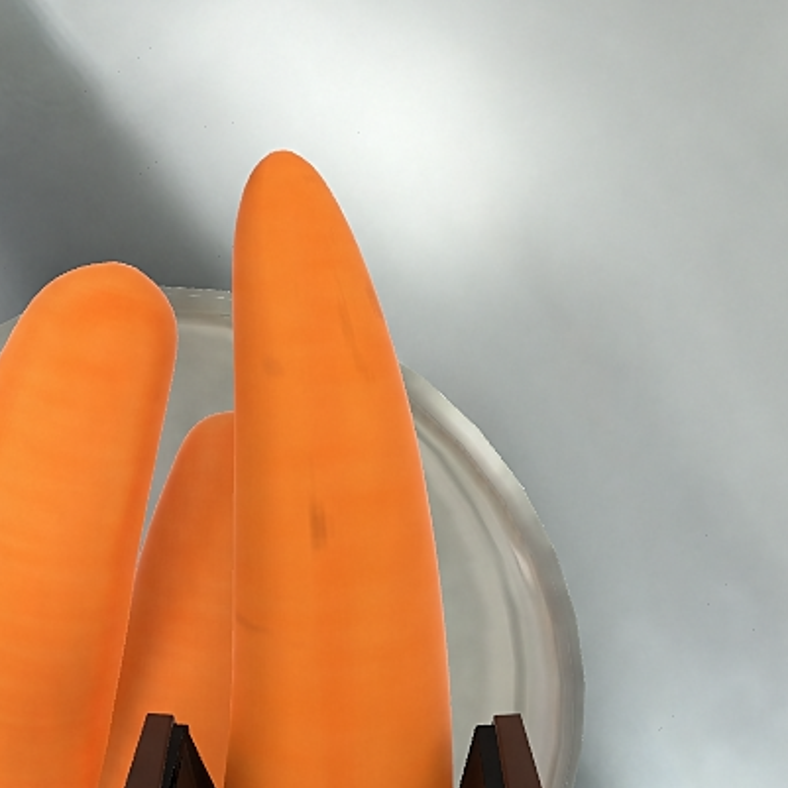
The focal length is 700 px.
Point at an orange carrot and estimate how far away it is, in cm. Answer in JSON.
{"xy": [321, 602], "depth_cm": 9.5}
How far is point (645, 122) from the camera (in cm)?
20.2
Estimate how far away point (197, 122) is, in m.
0.202
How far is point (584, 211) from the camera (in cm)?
20.1
